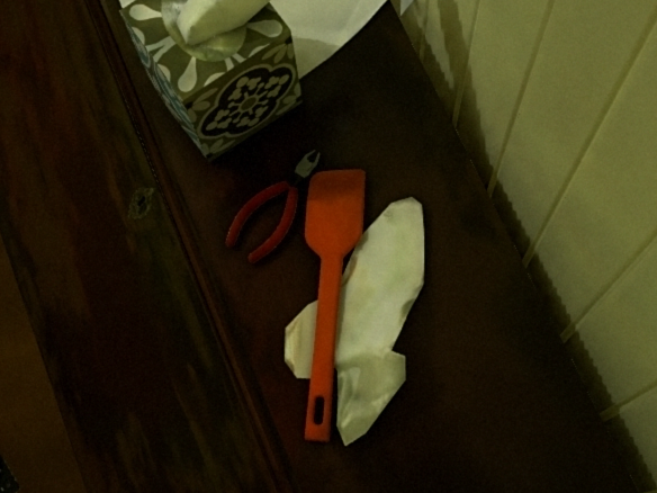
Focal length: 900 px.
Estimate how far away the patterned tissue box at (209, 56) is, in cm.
79.3
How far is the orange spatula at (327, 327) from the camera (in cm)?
85.7
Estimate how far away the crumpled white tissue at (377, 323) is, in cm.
86.0
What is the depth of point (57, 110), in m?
1.03
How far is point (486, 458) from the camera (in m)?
0.79
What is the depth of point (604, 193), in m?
0.65
